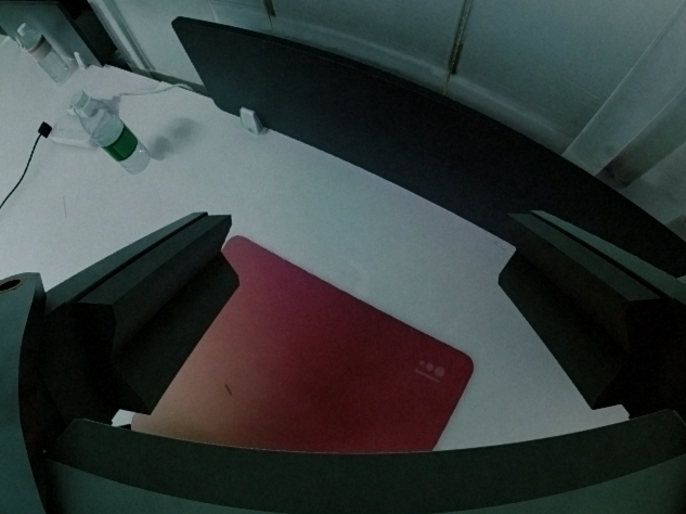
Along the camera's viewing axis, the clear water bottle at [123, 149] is 22.5 inches out.
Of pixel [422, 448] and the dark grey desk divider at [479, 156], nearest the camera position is the dark grey desk divider at [479, 156].
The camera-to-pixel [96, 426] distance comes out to 0.9 inches.
